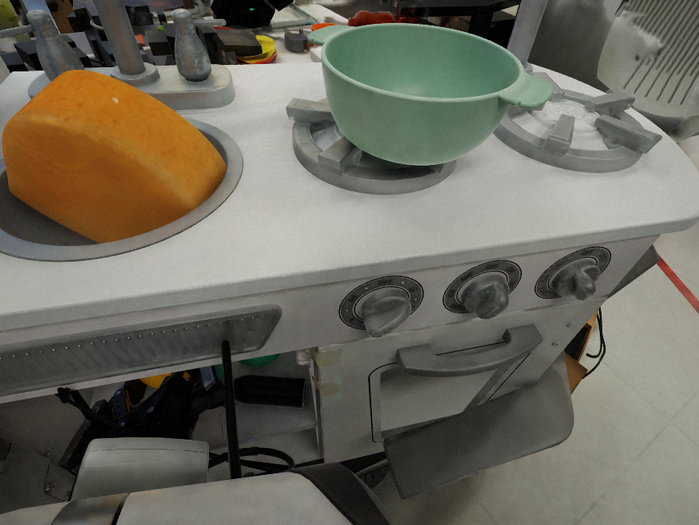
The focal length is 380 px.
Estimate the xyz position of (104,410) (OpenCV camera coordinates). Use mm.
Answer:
(-222, 135, 355)

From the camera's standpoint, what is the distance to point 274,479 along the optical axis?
0.170 metres

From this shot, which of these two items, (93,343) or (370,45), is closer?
(93,343)

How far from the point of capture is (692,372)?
3.733 ft

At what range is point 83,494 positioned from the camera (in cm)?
20.0

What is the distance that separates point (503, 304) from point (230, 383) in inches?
6.93

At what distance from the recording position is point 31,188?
0.246 metres

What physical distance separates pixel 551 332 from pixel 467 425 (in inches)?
5.07

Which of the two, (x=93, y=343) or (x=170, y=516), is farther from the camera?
(x=93, y=343)

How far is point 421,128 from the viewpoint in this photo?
0.645ft

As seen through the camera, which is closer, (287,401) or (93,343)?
(93,343)

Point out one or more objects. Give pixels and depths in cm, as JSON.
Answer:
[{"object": "orange sponge", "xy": [109, 152], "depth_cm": 20.9}, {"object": "oven knob", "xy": [478, 295], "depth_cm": 25.6}, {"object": "tap spout", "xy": [111, 22], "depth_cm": 29.3}, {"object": "tap knob", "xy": [196, 65], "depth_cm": 32.1}, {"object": "light green bowl", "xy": [432, 80], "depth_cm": 27.9}]

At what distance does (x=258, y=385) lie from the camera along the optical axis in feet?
1.343

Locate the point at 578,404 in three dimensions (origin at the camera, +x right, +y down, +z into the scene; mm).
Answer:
(658, 406, 1063)

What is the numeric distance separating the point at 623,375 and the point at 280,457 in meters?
1.240

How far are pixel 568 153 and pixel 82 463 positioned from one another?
364mm

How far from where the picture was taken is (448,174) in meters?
0.274

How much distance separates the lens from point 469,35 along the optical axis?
0.253 meters
